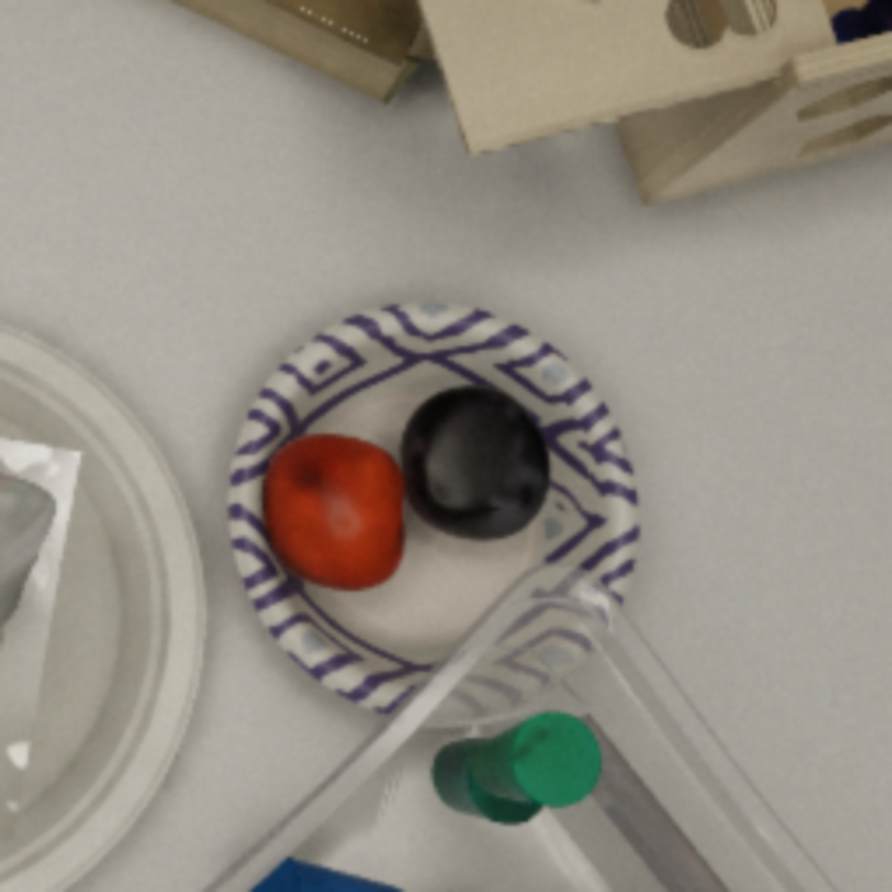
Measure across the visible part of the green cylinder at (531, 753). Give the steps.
Actual span ≈ 2.8 cm
Edges: (517, 724), (559, 807)
Apparent span = √((559 − 517)² + (807 − 724)²) = 93 px
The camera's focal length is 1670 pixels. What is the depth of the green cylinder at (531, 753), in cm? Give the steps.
Depth = focal length × actual span / apparent span = 1670 × 2.8 / 93 = 50.3 cm
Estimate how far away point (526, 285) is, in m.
0.663
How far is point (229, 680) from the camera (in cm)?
61.6
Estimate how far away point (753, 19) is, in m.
0.558
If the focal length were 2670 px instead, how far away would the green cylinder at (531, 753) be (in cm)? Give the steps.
Depth = focal length × actual span / apparent span = 2670 × 2.8 / 93 = 80.4 cm
